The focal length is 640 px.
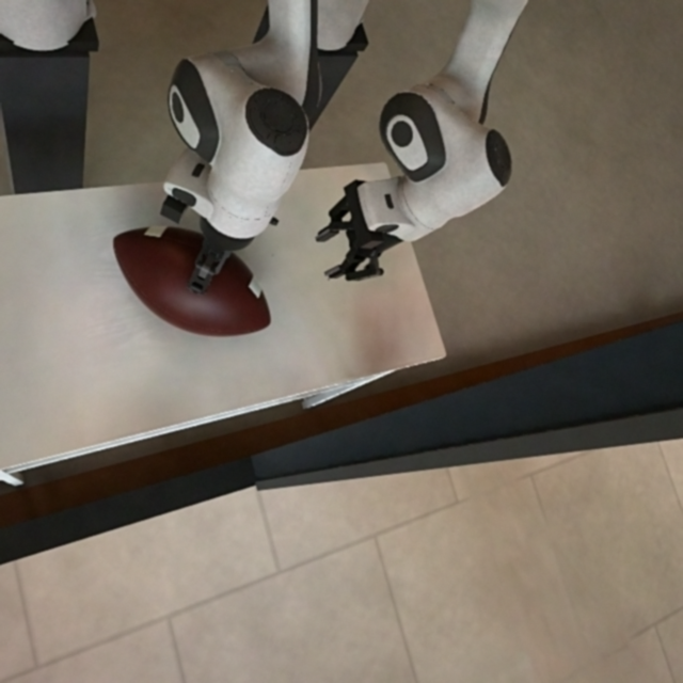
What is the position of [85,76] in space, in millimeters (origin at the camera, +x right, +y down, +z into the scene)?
(-431, -447, 1084)

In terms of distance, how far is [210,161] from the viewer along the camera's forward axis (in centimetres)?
71.6

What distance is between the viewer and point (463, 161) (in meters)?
0.80

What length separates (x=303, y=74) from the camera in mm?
732

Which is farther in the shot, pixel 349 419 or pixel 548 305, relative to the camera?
pixel 548 305

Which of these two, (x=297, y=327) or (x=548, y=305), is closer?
(x=297, y=327)

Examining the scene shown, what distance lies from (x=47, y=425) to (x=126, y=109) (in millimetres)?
1261

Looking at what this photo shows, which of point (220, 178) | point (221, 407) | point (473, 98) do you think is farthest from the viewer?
point (221, 407)

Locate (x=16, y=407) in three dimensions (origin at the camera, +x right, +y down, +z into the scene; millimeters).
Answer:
(-467, 94, 923)

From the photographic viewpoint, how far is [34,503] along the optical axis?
1547 mm

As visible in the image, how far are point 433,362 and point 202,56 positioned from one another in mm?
1510

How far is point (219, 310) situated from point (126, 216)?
0.26 m

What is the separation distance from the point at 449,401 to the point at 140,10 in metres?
1.77

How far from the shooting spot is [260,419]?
5.954 feet

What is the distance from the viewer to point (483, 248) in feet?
7.48

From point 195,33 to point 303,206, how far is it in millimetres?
1184

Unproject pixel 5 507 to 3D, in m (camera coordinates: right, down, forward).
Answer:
(-0.795, 0.393, 1.522)

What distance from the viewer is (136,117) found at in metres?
1.89

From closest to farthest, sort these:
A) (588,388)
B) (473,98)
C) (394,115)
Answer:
(588,388) → (394,115) → (473,98)

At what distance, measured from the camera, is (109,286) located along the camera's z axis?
3.331ft

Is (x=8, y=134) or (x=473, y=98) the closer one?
(x=473, y=98)

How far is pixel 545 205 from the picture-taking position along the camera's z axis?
2.45 meters

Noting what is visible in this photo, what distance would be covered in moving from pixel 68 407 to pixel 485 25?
77.8cm
